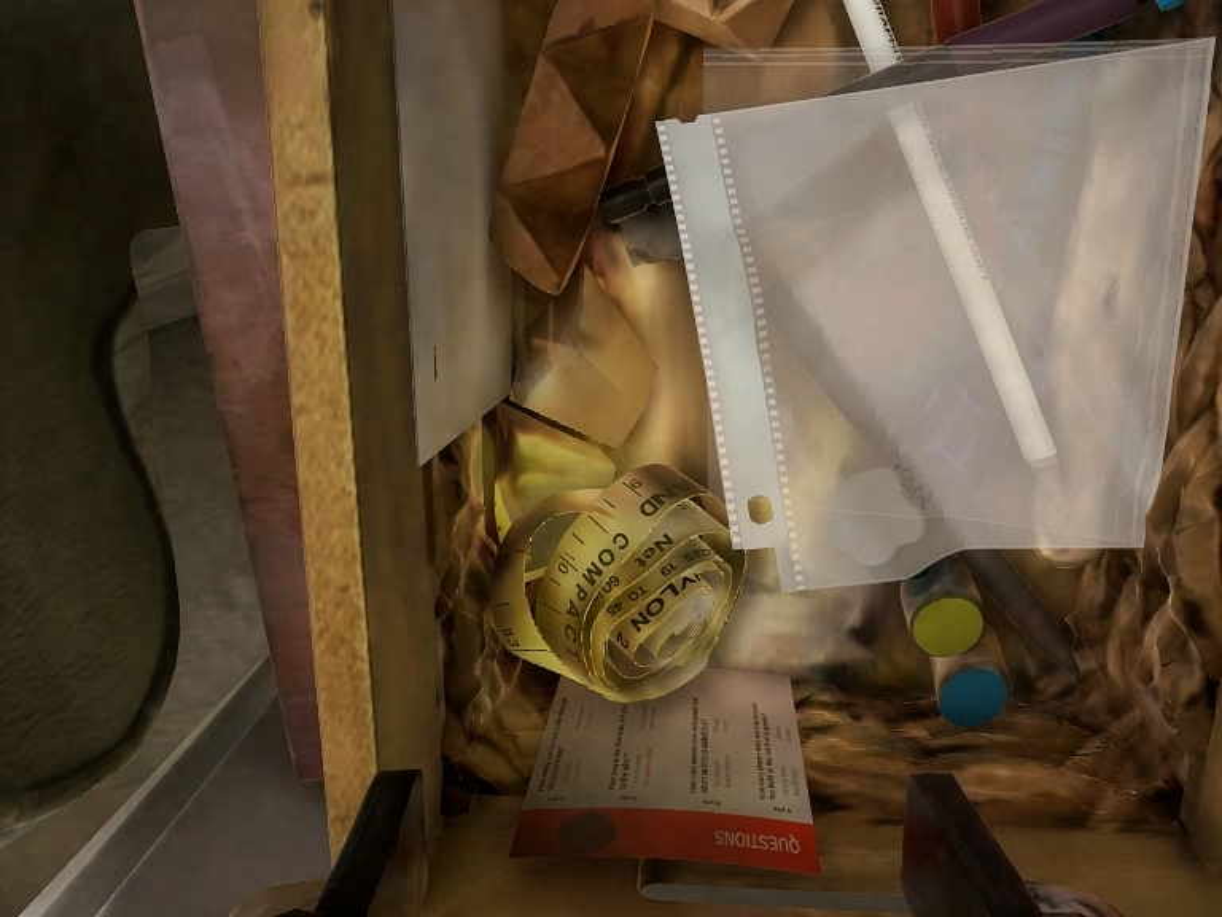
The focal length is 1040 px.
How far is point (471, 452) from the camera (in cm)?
25.8
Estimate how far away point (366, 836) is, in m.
0.15
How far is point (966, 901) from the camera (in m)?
0.14
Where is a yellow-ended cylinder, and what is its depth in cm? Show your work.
Location: (941, 632)
Edge pixels: (928, 573), (959, 652)
Span in pixels = √((959 − 928)² + (652 − 573)²) = 85 px
Actual span ≈ 2.2 cm
Distance = focal length × actual span / span in pixels = 1040 × 2.2 / 85 = 26.9 cm
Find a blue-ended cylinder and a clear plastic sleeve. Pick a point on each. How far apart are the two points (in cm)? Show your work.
Blue-ended cylinder: at (969, 672), depth ≈ 27.1 cm
Clear plastic sleeve: at (912, 261), depth ≈ 24.7 cm
Gap across the image ≈ 10.5 cm
Depth gap = 27.1 − 24.7 = 2.4 cm
Straight-line distance = √(gap across the image² + depth gap²) = √(10.5² + 2.4²) = 10.8 cm
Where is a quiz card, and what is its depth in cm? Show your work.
Location: (600, 790)
Edge pixels: (536, 758), (804, 773)
Span in pixels = √((804 − 536)² + (773 − 758)²) = 268 px
Actual span ≈ 6.6 cm
Distance = focal length × actual span / span in pixels = 1040 × 6.6 / 268 = 25.6 cm
